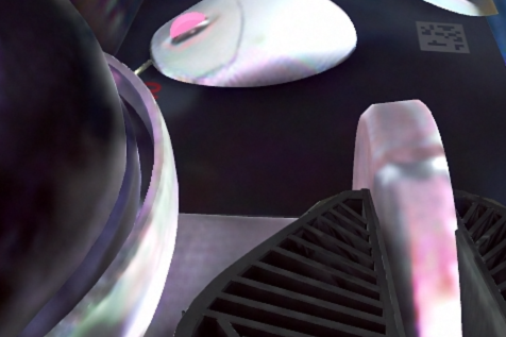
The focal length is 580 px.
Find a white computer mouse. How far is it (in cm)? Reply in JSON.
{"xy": [200, 50], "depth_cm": 28.4}
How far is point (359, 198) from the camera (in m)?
0.094
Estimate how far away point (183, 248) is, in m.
0.120
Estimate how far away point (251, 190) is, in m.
0.252
